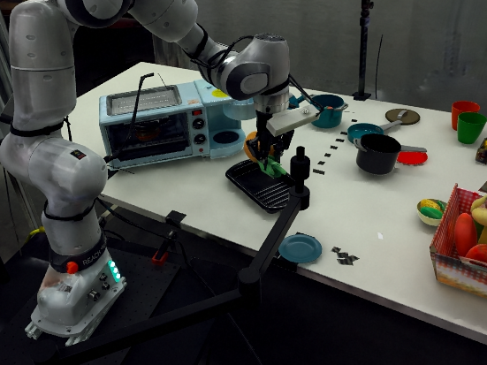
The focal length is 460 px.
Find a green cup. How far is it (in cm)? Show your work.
Location: (467, 123)
Endpoints: (471, 112), (471, 143)
Size in pixels = 143 - 112 = 31 px
True size ≈ 10.1 cm
Distance from the camera = focal length · true size / size in pixels = 460 · 10.1 / 31 = 149.9 cm
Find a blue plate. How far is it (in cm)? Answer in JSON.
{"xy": [310, 250], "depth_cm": 111.5}
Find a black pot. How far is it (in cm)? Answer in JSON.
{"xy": [386, 151], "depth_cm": 137.9}
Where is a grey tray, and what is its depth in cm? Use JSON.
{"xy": [171, 95], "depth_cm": 146.4}
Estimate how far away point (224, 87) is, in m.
1.041
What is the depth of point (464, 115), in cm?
143.9
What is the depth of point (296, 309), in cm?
191.0
